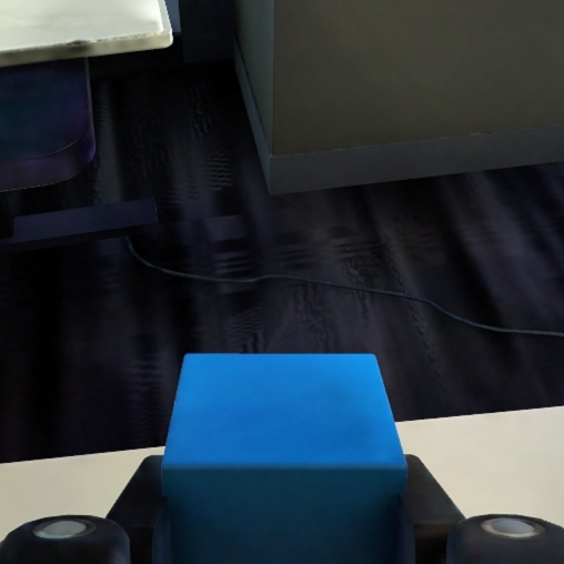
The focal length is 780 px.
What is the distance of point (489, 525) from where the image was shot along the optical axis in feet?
0.242

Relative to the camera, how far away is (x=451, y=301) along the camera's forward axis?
146.4 centimetres

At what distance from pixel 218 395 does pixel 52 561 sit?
0.145ft

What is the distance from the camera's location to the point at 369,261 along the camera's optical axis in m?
1.535

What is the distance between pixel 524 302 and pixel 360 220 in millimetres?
369

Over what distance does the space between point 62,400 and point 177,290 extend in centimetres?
30.4

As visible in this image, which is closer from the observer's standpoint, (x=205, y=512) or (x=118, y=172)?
(x=205, y=512)

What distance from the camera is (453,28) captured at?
1456 millimetres

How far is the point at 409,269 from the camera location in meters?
1.521

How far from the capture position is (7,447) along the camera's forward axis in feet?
4.072

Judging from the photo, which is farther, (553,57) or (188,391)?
(553,57)

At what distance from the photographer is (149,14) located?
0.375 meters

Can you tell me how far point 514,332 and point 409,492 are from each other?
137.5 centimetres

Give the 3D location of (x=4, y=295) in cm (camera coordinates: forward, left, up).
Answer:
(146.5, 52.4, -2.6)

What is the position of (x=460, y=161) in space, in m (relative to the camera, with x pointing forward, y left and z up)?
(1.696, -0.387, 0.262)

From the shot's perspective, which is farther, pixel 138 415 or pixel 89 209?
pixel 89 209

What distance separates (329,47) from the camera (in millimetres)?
1435
